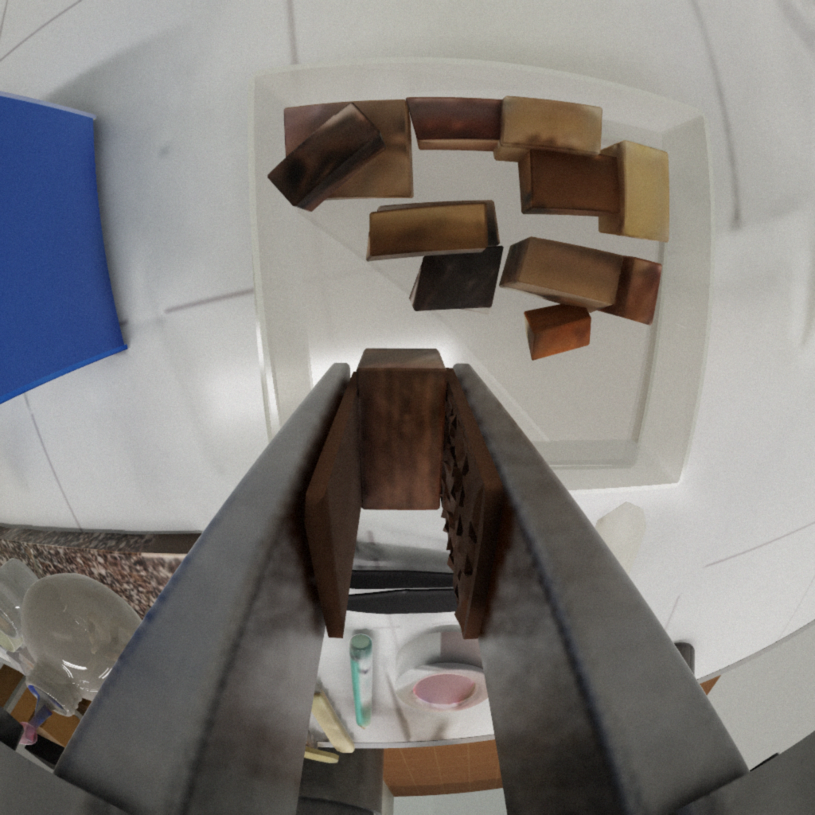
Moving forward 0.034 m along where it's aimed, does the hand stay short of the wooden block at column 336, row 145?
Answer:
nope
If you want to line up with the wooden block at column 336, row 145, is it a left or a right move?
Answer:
left
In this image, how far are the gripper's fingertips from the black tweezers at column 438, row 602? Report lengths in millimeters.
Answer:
105 mm
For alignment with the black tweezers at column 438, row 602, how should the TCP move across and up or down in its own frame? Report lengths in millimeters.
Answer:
15 mm right, 97 mm down
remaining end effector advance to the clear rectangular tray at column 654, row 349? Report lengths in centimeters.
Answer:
3.8 cm
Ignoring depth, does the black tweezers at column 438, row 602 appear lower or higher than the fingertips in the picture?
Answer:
lower
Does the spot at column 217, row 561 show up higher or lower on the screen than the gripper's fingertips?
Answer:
lower
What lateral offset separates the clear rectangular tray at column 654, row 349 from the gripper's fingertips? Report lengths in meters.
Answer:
0.086 m right
